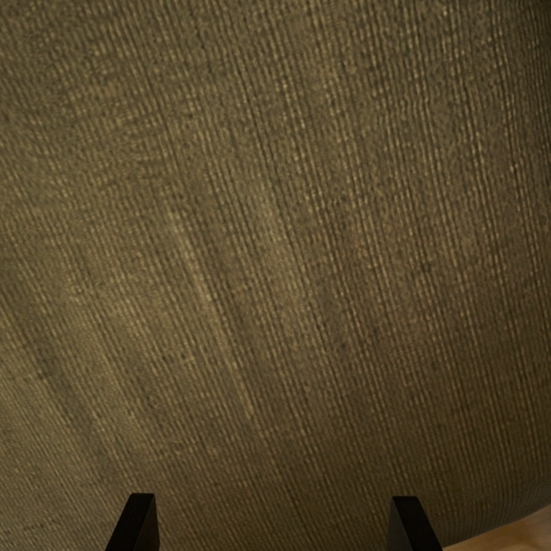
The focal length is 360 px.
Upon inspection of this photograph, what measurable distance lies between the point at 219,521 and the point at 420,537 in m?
0.20

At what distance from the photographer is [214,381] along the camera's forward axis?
219 mm

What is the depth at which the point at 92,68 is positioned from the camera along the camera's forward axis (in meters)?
0.18

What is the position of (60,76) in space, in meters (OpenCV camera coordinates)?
(-0.108, -0.100, 0.180)

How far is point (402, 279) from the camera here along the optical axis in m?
0.21

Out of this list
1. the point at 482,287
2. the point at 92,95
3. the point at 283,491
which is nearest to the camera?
the point at 92,95

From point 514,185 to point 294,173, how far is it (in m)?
0.13

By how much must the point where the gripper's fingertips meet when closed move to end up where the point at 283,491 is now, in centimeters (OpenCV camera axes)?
(0.6, 7.1, 12.1)

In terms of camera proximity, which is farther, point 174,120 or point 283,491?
point 283,491

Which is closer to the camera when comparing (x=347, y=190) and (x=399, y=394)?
(x=347, y=190)

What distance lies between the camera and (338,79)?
0.18 meters

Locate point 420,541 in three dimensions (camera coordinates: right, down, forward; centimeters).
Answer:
(3.6, 6.7, 9.0)

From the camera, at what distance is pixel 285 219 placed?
0.633 ft

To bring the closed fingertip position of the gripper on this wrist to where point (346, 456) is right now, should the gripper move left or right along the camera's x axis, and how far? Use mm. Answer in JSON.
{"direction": "right", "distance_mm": 46}

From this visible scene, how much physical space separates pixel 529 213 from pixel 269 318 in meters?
0.16

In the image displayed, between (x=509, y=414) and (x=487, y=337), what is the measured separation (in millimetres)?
58

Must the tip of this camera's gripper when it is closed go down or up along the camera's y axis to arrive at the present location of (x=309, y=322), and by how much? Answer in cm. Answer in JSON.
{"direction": "up", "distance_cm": 4.5}

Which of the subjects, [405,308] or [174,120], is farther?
[405,308]

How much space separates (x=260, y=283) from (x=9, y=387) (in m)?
0.17

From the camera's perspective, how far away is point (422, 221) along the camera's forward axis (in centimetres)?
20.3

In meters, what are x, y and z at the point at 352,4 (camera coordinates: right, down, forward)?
(0.038, -0.133, 0.175)

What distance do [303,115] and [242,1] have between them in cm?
5.9

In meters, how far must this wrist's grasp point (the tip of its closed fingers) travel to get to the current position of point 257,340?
0.10

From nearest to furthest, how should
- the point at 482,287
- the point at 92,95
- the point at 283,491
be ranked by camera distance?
the point at 92,95 < the point at 482,287 < the point at 283,491

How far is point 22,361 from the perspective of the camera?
0.21 m

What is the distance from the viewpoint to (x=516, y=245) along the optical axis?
21.0 centimetres

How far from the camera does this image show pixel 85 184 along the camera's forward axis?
0.19 meters
